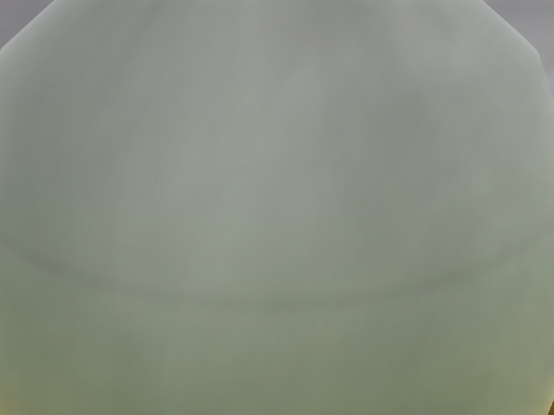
Depth to point (539, 132), please.
Options: 3.8 centimeters | 0.9 centimeters | 2.4 centimeters | 1.5 centimeters
3.8 centimeters
What distance separates point (170, 314) from the camera?
Options: 4.7 centimeters | 3.1 centimeters | 2.0 centimeters
3.1 centimeters
1.3 centimeters — is point (105, 130) closer than that to the camera?
Options: Yes | No
No
distance camera point (255, 35)
Options: 13.9 centimeters | 1.6 centimeters | 3.3 centimeters | 6.7 centimeters
3.3 centimeters
What is the depth value of point (483, 250)?
Options: 3.4 centimeters | 6.6 centimeters | 13.2 centimeters | 26.1 centimeters
3.4 centimeters
Estimate the distance between the camera and point (307, 283).
Options: 5.3 centimeters | 3.0 centimeters
3.0 centimeters
How much distance separates the camera from point (115, 85)?
Options: 0.8 centimeters | 1.6 centimeters | 3.3 centimeters
3.3 centimeters
